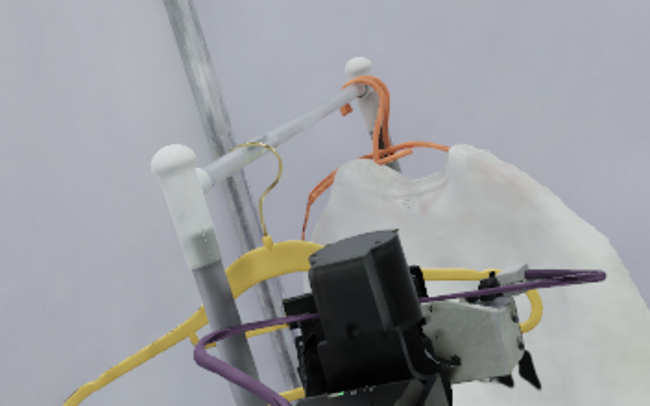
**Estimate depth: the clothes rack at (x=198, y=248). Tell me briefly.**
Approximately 0.710 metres.

**Estimate depth: the yellow hanger at (x=71, y=405). Tell me briefly.**
Approximately 0.833 metres.

**Estimate depth: the orange hanger at (x=377, y=152). Tell me briefly.**
Approximately 1.173 metres.

**Estimate depth: point (x=222, y=285). Tell me briefly.**
Approximately 0.717 metres.

